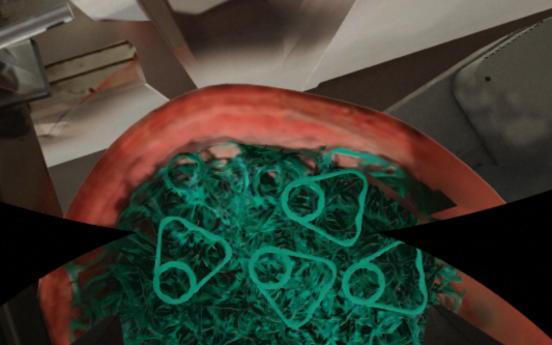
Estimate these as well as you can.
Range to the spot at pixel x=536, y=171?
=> 0.823 m.
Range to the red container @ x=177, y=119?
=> 0.378 m.
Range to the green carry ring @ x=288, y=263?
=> 0.392 m.
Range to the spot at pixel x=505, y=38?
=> 1.071 m.
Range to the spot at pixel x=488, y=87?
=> 0.945 m.
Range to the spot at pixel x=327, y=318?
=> 0.405 m.
